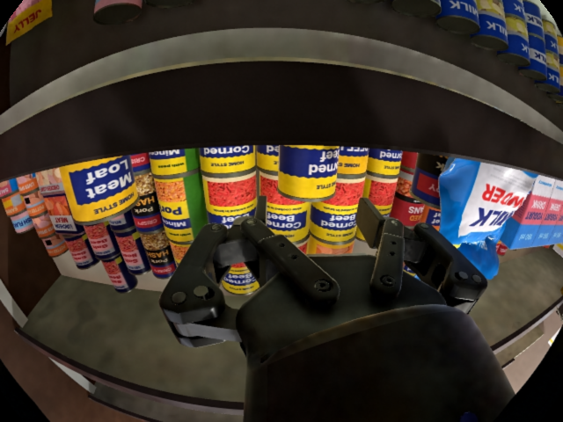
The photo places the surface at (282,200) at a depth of 10.0 inches.
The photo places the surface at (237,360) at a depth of 11.7 inches.
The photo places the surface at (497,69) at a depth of 9.1 inches.
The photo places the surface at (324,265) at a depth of 3.7 inches.
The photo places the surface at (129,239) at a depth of 11.6 inches.
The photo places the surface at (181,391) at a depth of 9.3 inches.
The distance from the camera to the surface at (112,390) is 16.3 inches.
